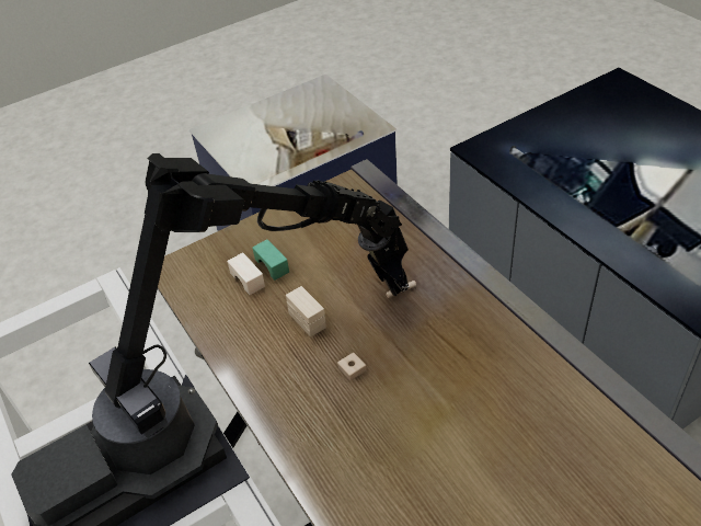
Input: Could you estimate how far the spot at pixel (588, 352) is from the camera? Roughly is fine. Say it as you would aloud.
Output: One hundred one centimetres
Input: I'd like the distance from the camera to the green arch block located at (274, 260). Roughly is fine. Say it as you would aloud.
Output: One hundred fourteen centimetres
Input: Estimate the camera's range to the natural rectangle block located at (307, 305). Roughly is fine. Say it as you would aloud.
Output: One hundred five centimetres
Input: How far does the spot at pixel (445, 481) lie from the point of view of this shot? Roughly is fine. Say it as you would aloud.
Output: Eighty-nine centimetres
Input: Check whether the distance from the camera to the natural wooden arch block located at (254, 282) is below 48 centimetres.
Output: No
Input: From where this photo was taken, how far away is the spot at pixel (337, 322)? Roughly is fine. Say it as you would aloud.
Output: One hundred eight centimetres
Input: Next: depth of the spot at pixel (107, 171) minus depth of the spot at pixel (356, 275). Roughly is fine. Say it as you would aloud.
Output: One hundred fifty centimetres
